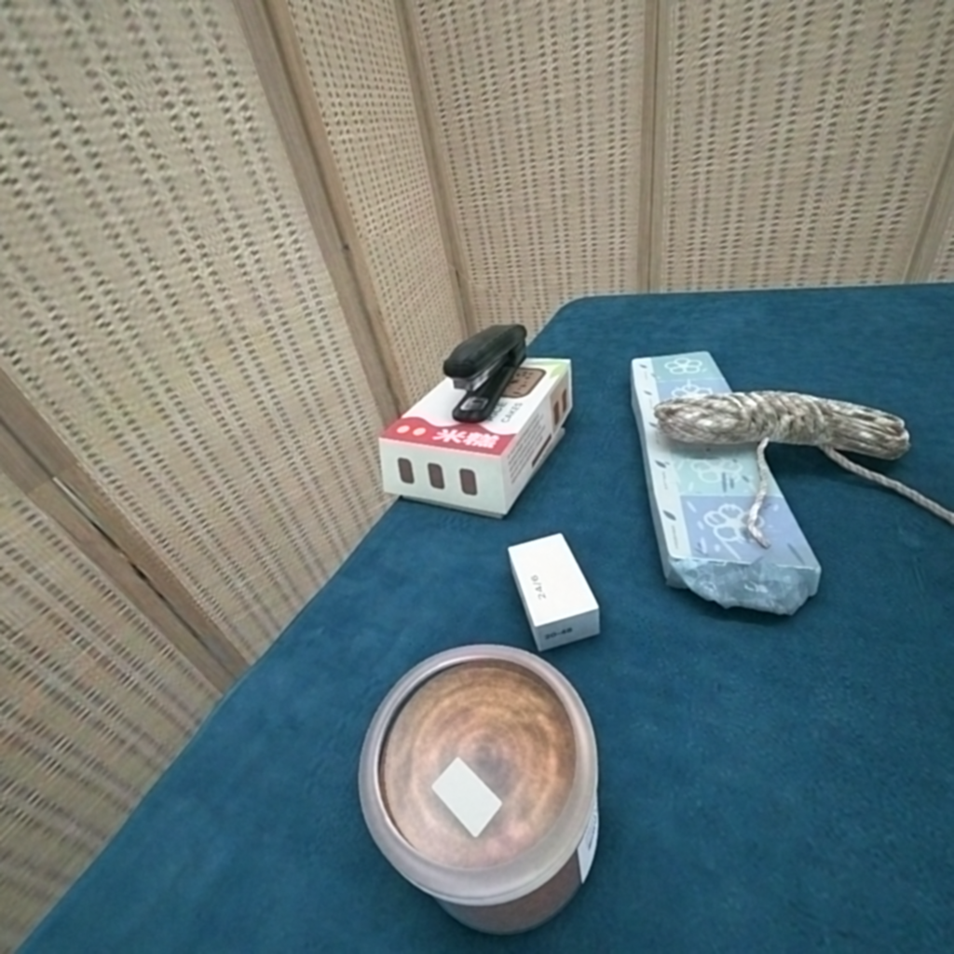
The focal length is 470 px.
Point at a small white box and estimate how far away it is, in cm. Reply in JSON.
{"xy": [566, 599], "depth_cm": 26.8}
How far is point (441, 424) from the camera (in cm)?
38.9
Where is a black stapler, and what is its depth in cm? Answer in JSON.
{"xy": [485, 373], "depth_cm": 38.6}
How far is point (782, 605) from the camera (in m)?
0.26
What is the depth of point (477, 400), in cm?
39.2
